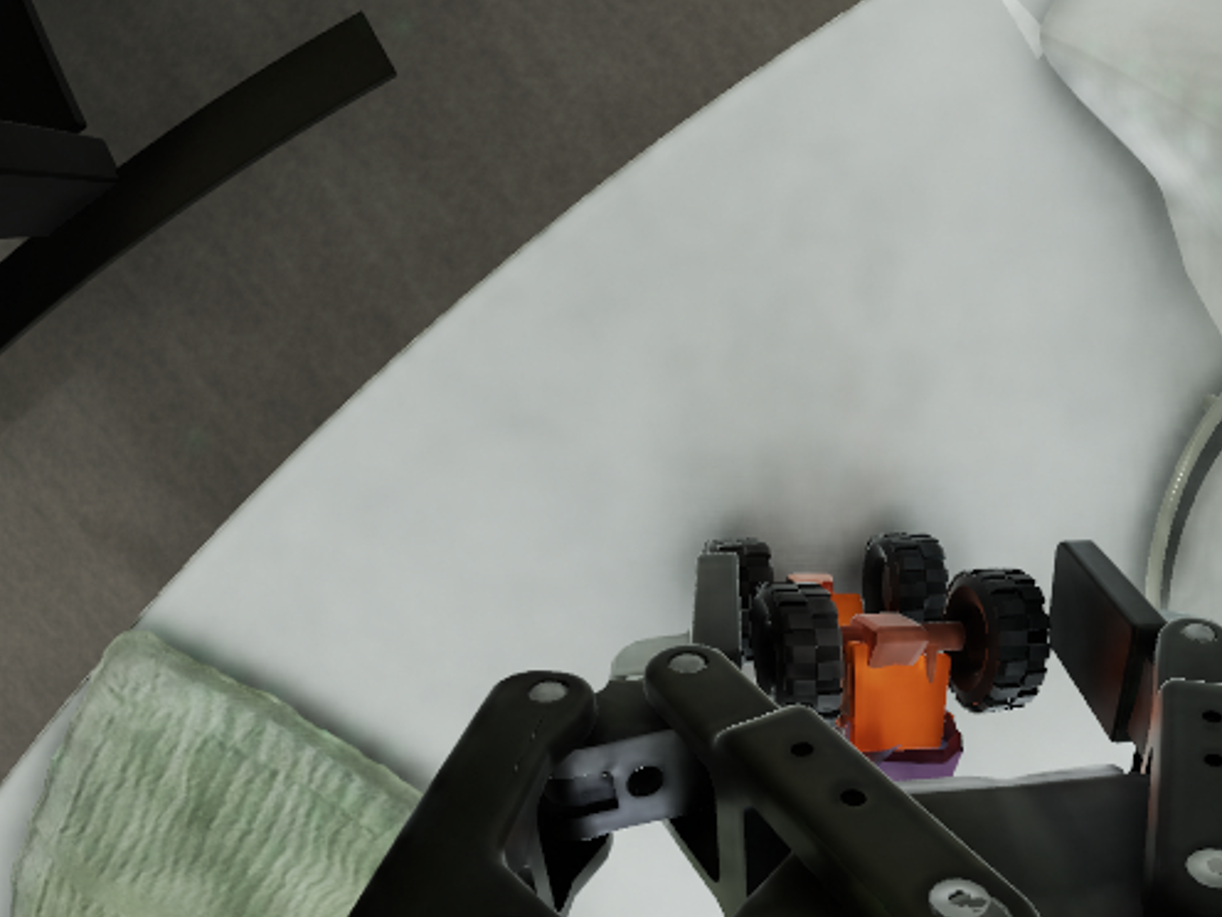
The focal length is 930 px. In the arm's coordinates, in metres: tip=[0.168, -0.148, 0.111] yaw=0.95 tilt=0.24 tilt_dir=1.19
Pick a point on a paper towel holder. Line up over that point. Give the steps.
Paper towel holder: pixel (1151, 595)
Spot straight below the gripper: (812, 519)
Offset right in the picture ≈ 0.098 m
Offset up in the picture ≈ -0.031 m
Picture right, in the arm's axes = (cos(yaw), sin(yaw)) = (cos(0.95), sin(0.95)) = (0.582, 0.813)
Picture up, in the arm's axes = (-sin(yaw), cos(yaw)) = (-0.813, 0.582)
Move = offset right × picture right + offset up × picture up = 0.098 × (0.582, 0.813) + (-0.031) × (-0.813, 0.582) = (0.082, 0.062) m
Target = tip + move = (0.168, -0.148) + (0.082, 0.062) = (0.250, -0.086) m
Distance to move = √(0.082² + 0.062²) = 0.103 m
Lined up to begin with (within 0.02 m)? 0.103 ≥ 0.02, so no
